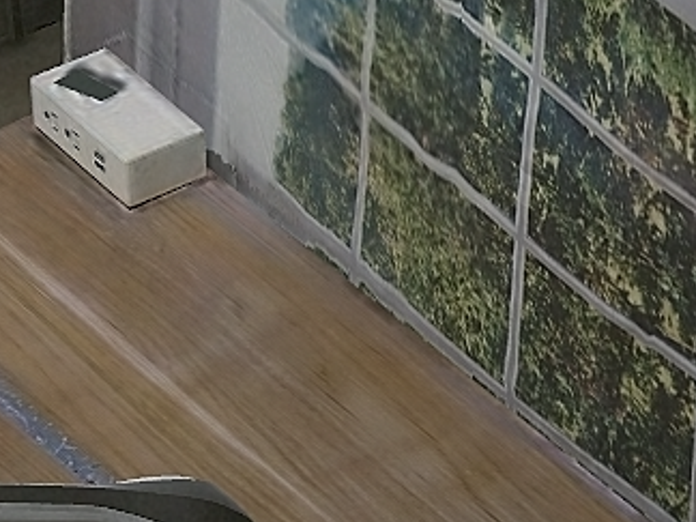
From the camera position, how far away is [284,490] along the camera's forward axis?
346.5cm

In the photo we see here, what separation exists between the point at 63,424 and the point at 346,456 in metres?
0.21

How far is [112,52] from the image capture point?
153.51 inches

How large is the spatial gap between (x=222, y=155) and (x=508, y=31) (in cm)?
45.9

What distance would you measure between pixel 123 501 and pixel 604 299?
91.7 cm

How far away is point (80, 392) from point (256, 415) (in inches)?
5.17

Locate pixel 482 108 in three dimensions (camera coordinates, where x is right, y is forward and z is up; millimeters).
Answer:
(93, 3445, 105)

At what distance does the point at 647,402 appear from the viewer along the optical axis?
11.082 feet

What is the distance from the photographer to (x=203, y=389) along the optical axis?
3559 millimetres

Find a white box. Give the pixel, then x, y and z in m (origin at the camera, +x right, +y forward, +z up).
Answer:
[138, 170], at (-0.156, 3.714, 0.067)

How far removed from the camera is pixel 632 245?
3.33m

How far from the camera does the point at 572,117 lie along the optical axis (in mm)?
3346

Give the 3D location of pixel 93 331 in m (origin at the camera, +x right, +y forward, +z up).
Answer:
(-0.185, 3.618, -0.052)

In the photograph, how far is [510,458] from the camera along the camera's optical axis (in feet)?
11.42

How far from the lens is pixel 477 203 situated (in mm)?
3484
